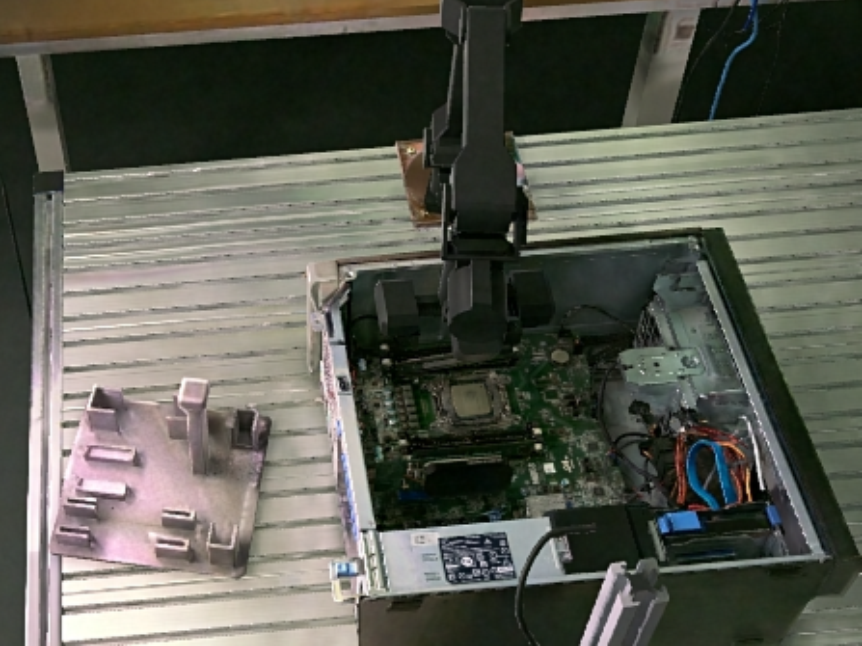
Before I pick it up, is the parts holder tray at x=168, y=473 wider than 0.37 metres?
no
What's the camera's distance to the cpu at x=477, y=407?
1.55 metres
Range to the parts holder tray at x=168, y=473?
1.54 metres
